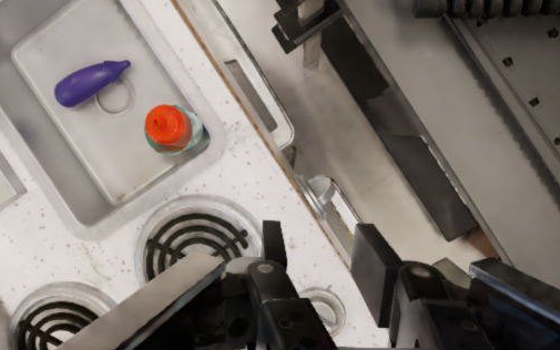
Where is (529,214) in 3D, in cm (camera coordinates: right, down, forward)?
(14.1, 2.3, 26.2)

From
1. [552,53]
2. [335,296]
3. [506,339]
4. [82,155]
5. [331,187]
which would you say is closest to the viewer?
[506,339]

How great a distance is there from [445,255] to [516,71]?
0.805 metres

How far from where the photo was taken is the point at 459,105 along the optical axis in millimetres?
258

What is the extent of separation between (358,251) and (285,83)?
32.40 inches

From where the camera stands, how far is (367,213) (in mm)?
978

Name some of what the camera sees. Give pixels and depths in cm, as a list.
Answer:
- purple eggplant (81, 84): 45.2 cm

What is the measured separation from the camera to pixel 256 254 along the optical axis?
0.416m

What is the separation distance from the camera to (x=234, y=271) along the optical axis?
13.2 centimetres

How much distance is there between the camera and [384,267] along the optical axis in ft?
0.446

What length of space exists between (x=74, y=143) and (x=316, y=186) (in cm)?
27.5

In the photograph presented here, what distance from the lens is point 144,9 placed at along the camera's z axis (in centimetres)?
40.1

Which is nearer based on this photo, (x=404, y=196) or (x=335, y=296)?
(x=335, y=296)

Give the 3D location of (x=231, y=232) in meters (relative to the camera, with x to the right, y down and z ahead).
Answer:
(-0.045, 0.052, 0.403)

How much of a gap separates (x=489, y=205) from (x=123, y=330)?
233mm

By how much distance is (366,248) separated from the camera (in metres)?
0.154

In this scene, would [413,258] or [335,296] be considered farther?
[413,258]

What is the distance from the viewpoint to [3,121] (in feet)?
1.372
